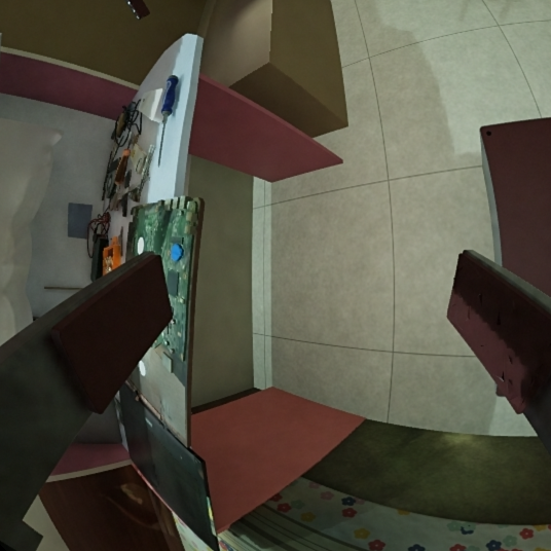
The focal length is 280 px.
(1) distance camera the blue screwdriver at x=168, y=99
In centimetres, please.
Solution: 40.6
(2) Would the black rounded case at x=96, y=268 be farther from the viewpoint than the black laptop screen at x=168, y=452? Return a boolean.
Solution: true
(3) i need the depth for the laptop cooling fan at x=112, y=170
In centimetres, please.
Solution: 62.1
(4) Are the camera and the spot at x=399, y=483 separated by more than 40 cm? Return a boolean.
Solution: true
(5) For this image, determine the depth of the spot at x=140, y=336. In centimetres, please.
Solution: 6.5
